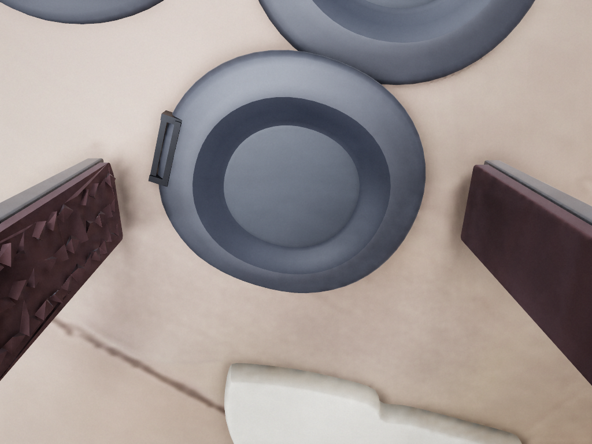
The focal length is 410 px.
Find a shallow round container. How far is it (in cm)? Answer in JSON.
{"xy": [273, 187], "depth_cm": 10.3}
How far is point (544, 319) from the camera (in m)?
0.069
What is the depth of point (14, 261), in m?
0.061
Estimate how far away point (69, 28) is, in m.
0.091
